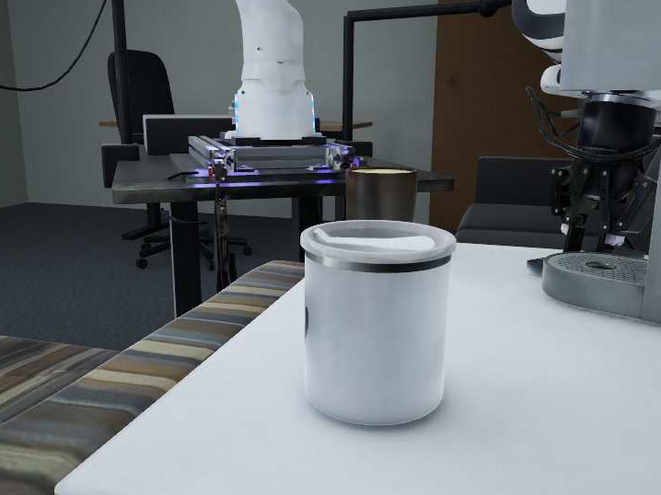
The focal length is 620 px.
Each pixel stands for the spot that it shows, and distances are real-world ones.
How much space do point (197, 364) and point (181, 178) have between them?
59.2 cm

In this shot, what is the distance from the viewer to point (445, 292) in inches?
14.25

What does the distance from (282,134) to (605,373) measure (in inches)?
31.39

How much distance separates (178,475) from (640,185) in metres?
0.537

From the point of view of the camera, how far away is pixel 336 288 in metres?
0.347

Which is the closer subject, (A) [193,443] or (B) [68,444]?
(A) [193,443]

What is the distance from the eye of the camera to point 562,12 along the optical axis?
2.156 ft

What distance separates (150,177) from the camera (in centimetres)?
111.2

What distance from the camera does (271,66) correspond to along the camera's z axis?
1108mm

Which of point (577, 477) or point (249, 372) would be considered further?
point (249, 372)

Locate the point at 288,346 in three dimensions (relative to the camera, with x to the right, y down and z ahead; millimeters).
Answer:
(-32, 76, 481)

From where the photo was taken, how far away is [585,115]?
2.217 feet

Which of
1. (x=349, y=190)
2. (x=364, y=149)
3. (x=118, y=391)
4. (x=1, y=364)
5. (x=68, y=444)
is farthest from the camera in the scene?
(x=364, y=149)

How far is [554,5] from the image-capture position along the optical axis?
0.662 metres

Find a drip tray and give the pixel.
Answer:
[570,283]

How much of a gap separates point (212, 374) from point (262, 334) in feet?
0.266

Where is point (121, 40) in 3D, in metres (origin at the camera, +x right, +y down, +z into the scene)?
(-0.456, -0.450, 1.359)

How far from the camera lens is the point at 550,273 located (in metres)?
0.591
